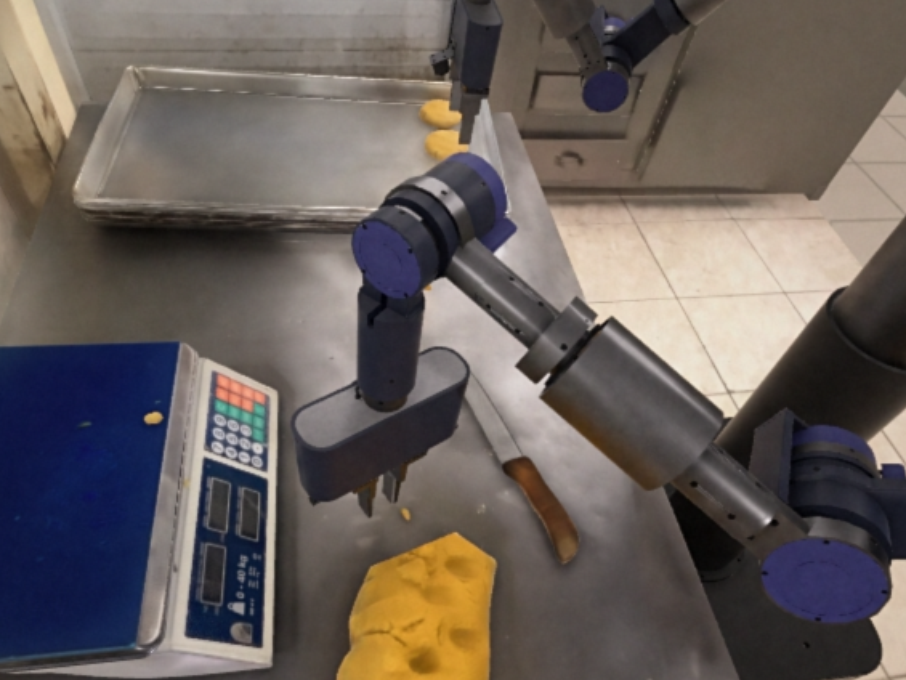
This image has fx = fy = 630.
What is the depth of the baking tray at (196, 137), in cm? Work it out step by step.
Actual span ≈ 51.9 cm
Edge pixels: (94, 133), (424, 146)
Span in the image = √((424 − 94)² + (146 − 133)²) = 330 px
Depth = focal length × actual span / span in the image = 630 × 51.9 / 330 = 99.1 cm
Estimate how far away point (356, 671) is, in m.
0.534
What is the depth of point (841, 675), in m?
1.101
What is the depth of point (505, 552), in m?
0.677
